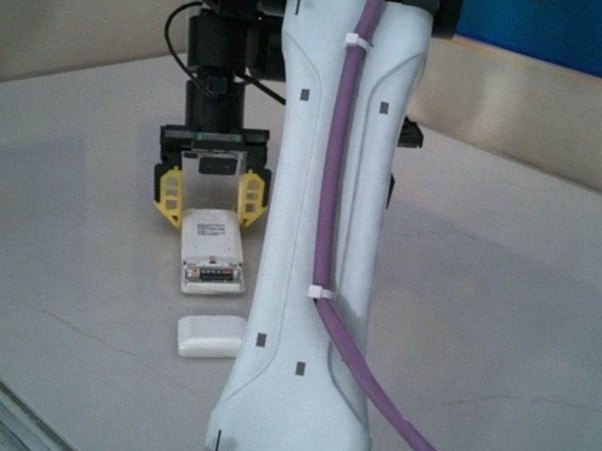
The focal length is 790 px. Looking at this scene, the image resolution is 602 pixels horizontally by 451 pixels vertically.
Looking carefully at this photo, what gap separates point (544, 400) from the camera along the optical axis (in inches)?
23.60

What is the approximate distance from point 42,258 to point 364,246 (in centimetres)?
46.5

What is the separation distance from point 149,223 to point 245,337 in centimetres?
48.9

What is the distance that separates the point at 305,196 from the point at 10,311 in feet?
1.300

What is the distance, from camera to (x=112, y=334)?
0.614 m

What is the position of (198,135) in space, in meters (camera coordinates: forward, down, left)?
(0.734, -0.083, 0.095)

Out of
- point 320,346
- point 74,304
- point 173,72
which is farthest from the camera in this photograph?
point 173,72

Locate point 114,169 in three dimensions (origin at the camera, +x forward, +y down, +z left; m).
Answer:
(0.882, -0.062, 0.207)

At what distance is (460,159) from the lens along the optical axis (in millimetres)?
1025

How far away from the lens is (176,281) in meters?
0.692

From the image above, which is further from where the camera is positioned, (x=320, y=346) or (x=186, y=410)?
(x=186, y=410)

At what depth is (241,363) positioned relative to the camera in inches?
12.02

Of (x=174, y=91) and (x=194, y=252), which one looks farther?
(x=174, y=91)

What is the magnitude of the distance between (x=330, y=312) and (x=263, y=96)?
895mm

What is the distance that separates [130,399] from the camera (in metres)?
0.551

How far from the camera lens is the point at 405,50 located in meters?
0.327

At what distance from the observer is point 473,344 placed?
2.150 feet

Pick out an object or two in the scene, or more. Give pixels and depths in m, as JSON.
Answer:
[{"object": "white remote control", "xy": [200, 228], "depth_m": 0.738}]
